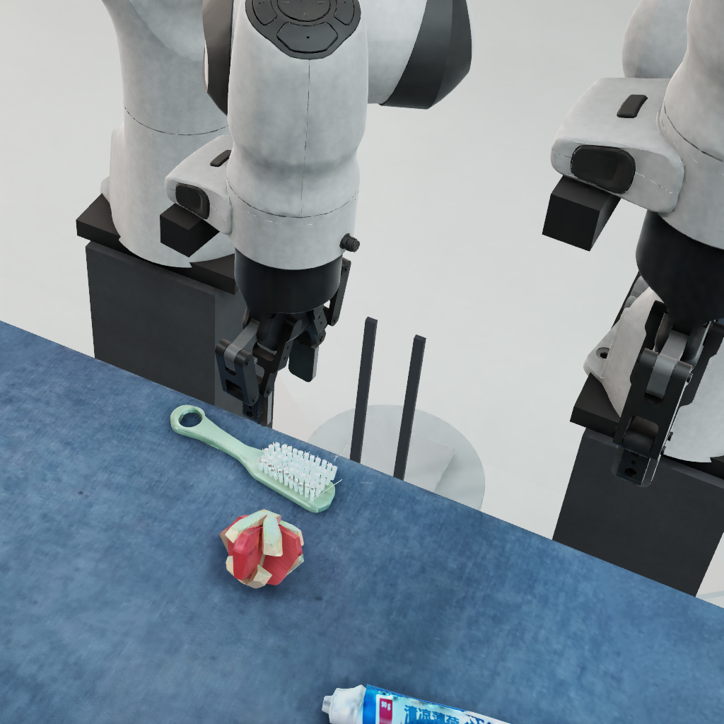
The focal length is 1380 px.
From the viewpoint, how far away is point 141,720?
96.9 cm

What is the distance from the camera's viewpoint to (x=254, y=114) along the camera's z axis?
0.835 metres

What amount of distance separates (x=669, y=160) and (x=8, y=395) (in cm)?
71.0

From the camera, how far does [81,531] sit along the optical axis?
1078 millimetres

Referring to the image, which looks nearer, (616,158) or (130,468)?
(616,158)

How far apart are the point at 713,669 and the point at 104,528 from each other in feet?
1.567

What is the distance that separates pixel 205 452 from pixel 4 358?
20.5cm

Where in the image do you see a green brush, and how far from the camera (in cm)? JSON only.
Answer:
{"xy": [283, 470], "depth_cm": 112.8}

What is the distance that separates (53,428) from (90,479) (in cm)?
6.4

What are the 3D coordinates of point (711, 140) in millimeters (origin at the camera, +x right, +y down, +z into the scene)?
(153, -97, 606)

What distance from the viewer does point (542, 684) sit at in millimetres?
1015

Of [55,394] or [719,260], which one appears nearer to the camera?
[719,260]

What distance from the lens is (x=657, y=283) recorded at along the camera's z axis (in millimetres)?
678

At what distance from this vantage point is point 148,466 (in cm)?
112.9

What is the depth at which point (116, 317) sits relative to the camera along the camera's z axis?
136.2 cm

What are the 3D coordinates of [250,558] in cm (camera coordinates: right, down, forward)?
(-8.2, 14.4, 101.2)

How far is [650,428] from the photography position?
2.307 ft

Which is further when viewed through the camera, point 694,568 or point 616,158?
point 694,568
